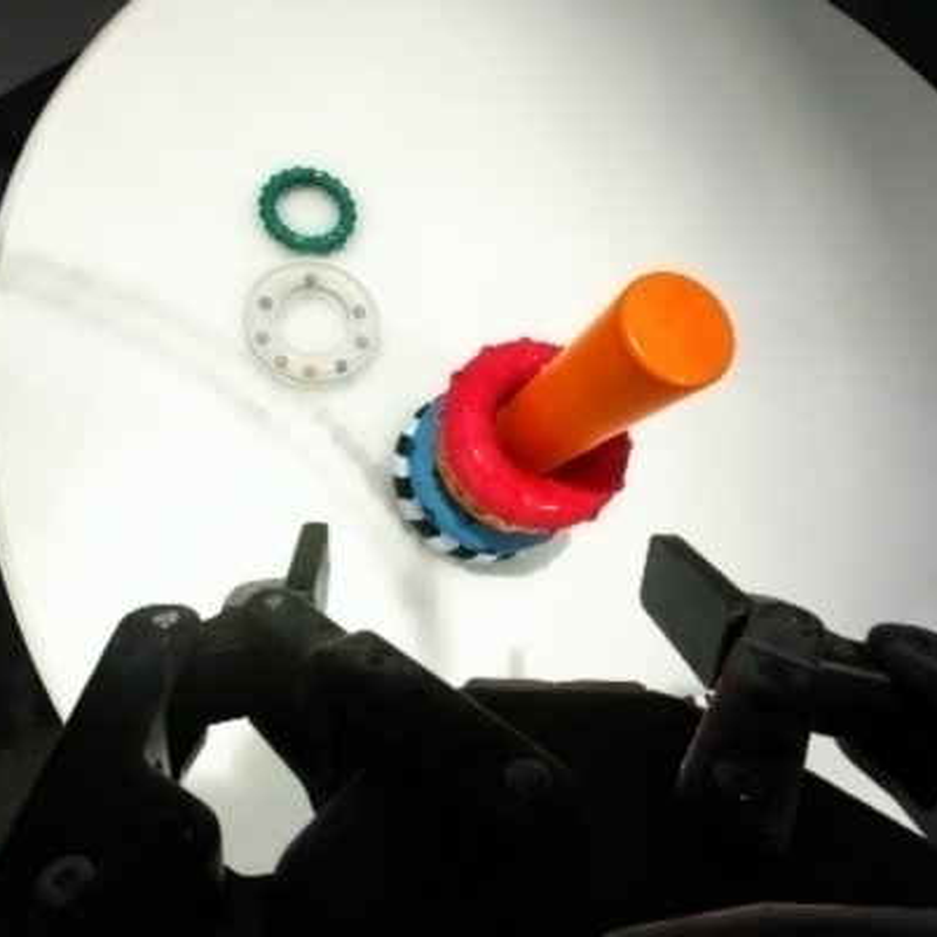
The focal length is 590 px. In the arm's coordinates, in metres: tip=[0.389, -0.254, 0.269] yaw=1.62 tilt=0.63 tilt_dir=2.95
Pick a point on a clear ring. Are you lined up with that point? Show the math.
Clear ring: pixel (265, 308)
Going straight down, the gripper lands at: (370, 585)
Offset right in the image ≈ -0.072 m
Offset up in the image ≈ 0.153 m
Image right, in the arm's axes = (cos(yaw), sin(yaw)) = (cos(1.62), sin(1.62)) = (-0.049, 0.999)
Image up, in the arm's axes = (-sin(yaw), cos(yaw)) = (-0.999, -0.049)
Move = offset right × image right + offset up × image up = -0.072 × (-0.049, 0.999) + 0.153 × (-0.999, -0.049) = (-0.149, -0.079) m
Goal = tip + move = (0.389, -0.254) + (-0.149, -0.079) = (0.240, -0.333) m
Length of the move = √((-0.149)² + (-0.079)²) = 0.169 m
Lined up (within 0.02 m)? 0.169 ≥ 0.02, so no
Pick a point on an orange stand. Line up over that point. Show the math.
Orange stand: pixel (582, 392)
Going straight down, the gripper lands at: (370, 585)
Offset right in the image ≈ 0.043 m
Offset up in the image ≈ 0.056 m
Image right, in the arm's axes = (cos(yaw), sin(yaw)) = (cos(1.62), sin(1.62)) = (-0.049, 0.999)
Image up, in the arm's axes = (-sin(yaw), cos(yaw)) = (-0.999, -0.049)
Move = offset right × image right + offset up × image up = 0.043 × (-0.049, 0.999) + 0.056 × (-0.999, -0.049) = (-0.058, 0.040) m
Goal = tip + move = (0.389, -0.254) + (-0.058, 0.040) = (0.331, -0.214) m
Length of the move = √((-0.058)² + 0.040²) = 0.070 m
Already lined up (within 0.02 m)? 0.070 ≥ 0.02, so no
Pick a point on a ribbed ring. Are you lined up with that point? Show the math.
Ribbed ring: pixel (584, 500)
Going straight down, the gripper lands at: (370, 585)
Offset right in the image ≈ 0.077 m
Offset up in the image ≈ 0.033 m
Image right, in the arm's axes = (cos(yaw), sin(yaw)) = (cos(1.62), sin(1.62)) = (-0.049, 0.999)
Image up, in the arm's axes = (-sin(yaw), cos(yaw)) = (-0.999, -0.049)
Move = offset right × image right + offset up × image up = 0.077 × (-0.049, 0.999) + 0.033 × (-0.999, -0.049) = (-0.037, 0.075) m
Goal = tip + move = (0.389, -0.254) + (-0.037, 0.075) = (0.352, -0.179) m
Length of the move = √((-0.037)² + 0.075²) = 0.084 m
Lined up (within 0.02 m)? 0.084 ≥ 0.02, so no
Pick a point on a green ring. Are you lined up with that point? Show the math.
Green ring: pixel (279, 186)
Going straight down, the gripper lands at: (370, 585)
Offset right in the image ≈ -0.072 m
Offset up in the image ≈ 0.251 m
Image right, in the arm's axes = (cos(yaw), sin(yaw)) = (cos(1.62), sin(1.62)) = (-0.049, 0.999)
Image up, in the arm's axes = (-sin(yaw), cos(yaw)) = (-0.999, -0.049)
Move = offset right × image right + offset up × image up = -0.072 × (-0.049, 0.999) + 0.251 × (-0.999, -0.049) = (-0.247, -0.084) m
Goal = tip + move = (0.389, -0.254) + (-0.247, -0.084) = (0.142, -0.338) m
Length of the move = √((-0.247)² + (-0.084)²) = 0.261 m
Lined up (within 0.02 m)? 0.261 ≥ 0.02, so no
